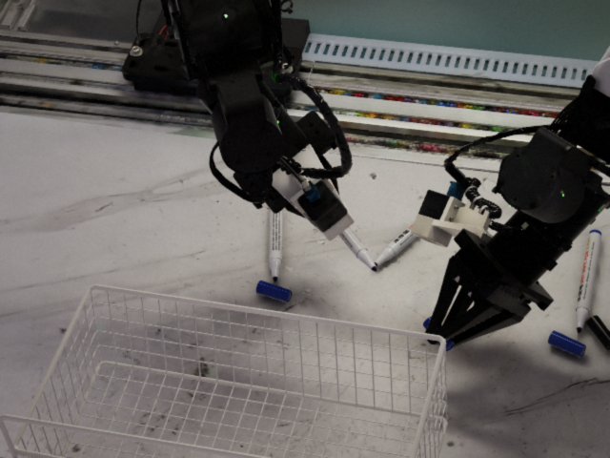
If I'm looking through this camera, how far away is the surface at (498, 392), in m?
=> 1.50 metres
If I'm looking through this camera, how far away is the white pen @ (389, 253), in m?
=> 1.61 metres
If I'm looking through this camera, how far away is the black pen cap @ (603, 333), in m?
=> 1.51 metres
If I'm looking through this camera, how far away is the white wire basket @ (72, 427), in m?
=> 0.99 metres
If I'm looking through this camera, how far away is the surface at (556, 152), in m?
=> 1.35 metres
If I'm looking through this camera, how far away is the blue pen cap @ (267, 288), in m?
=> 1.59 metres
Is the surface at (298, 95) less than 1 metre out from the lens?
=> no
